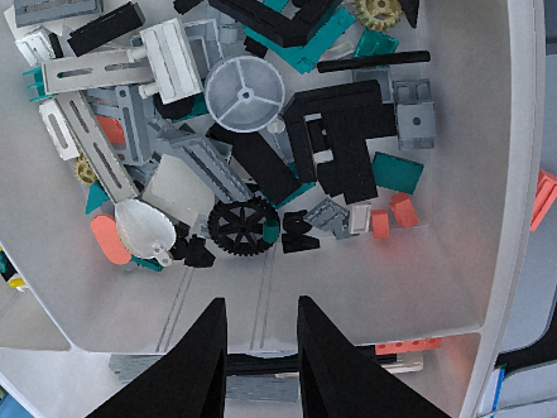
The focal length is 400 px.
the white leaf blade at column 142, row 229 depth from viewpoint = 8.3 inches
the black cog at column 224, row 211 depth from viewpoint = 7.8 inches
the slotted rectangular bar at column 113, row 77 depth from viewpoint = 6.2 inches
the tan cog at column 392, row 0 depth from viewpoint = 5.6 inches
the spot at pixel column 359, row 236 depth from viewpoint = 8.3 inches
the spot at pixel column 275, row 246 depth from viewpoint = 8.5 inches
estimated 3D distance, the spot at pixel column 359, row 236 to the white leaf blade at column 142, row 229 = 4.6 inches
